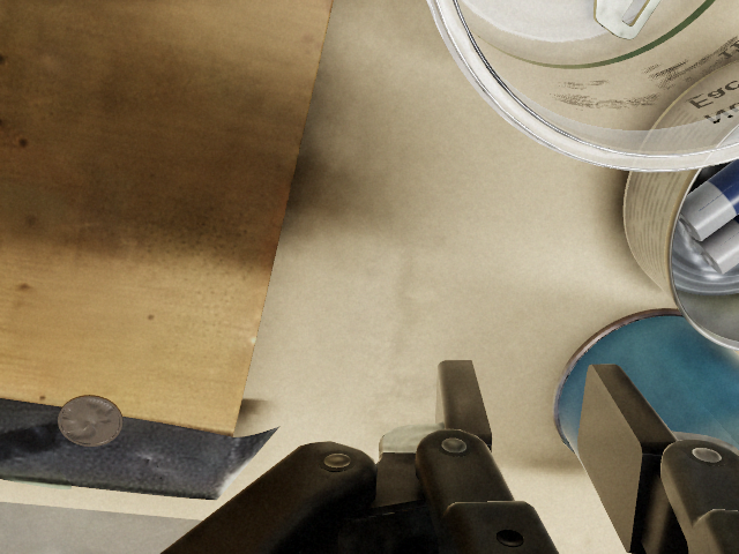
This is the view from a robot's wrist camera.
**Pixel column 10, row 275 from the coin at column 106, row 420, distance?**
5.2 cm or so.

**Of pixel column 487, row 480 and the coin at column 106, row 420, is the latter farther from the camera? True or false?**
True.

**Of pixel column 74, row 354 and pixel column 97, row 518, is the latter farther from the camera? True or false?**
True.

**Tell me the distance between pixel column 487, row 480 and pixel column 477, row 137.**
Close to 13.8 cm.

